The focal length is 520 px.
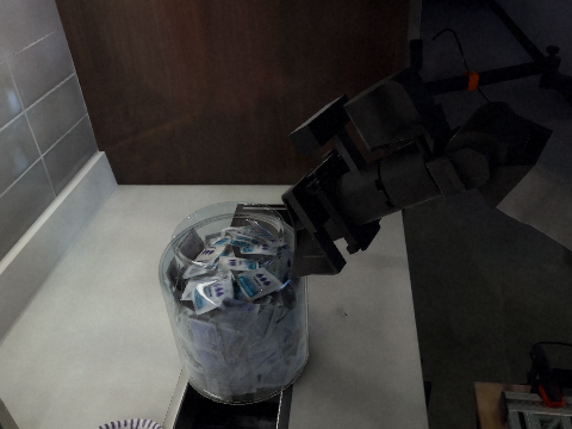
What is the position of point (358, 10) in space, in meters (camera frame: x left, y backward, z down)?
(-0.148, -1.053, -0.418)

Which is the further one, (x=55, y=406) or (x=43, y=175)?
(x=43, y=175)

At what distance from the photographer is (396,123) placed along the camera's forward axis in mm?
459

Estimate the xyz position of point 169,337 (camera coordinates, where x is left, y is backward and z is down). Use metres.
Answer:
(0.204, -0.914, 0.217)

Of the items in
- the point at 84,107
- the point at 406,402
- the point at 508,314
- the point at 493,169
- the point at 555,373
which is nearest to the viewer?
the point at 493,169

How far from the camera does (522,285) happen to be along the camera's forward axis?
2.162 meters

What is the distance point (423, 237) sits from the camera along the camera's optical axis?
2.469 m

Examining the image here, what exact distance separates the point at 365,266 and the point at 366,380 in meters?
0.275

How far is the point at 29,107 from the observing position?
1.038 meters

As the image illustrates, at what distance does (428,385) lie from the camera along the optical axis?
2.949 feet

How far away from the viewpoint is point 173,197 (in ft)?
4.247

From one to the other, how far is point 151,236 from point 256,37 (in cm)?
49.3

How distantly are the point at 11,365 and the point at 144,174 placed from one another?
580 mm

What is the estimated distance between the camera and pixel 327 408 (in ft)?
2.547

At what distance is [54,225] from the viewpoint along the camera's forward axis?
1.093m

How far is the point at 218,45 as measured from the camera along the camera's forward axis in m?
1.126

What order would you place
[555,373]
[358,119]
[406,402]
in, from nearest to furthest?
[358,119] < [406,402] < [555,373]

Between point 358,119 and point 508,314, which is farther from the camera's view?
point 508,314

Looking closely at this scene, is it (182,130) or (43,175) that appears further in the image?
(182,130)

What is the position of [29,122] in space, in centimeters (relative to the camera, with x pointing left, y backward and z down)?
(51.1, -103.9, -18.4)

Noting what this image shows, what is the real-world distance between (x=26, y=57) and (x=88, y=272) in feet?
1.451

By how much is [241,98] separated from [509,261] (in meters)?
1.631

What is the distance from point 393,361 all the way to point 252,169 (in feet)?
2.064
